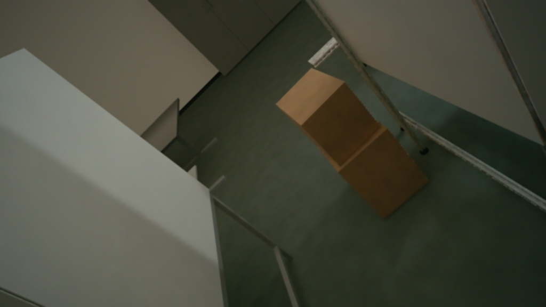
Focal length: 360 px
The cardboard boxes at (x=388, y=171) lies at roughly 184 cm from the camera.
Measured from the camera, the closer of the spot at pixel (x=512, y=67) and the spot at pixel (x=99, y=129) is the spot at pixel (x=512, y=67).
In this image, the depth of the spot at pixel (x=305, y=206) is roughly 252 cm.
